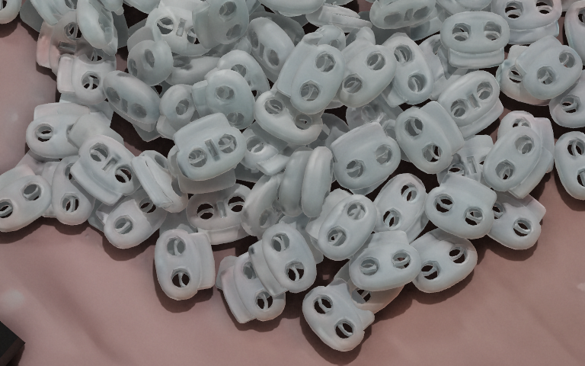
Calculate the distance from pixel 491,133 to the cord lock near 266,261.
8.5 centimetres
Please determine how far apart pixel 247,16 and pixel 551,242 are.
11.9 centimetres
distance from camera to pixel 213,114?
46.4 centimetres
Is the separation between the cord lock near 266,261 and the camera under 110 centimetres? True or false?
True
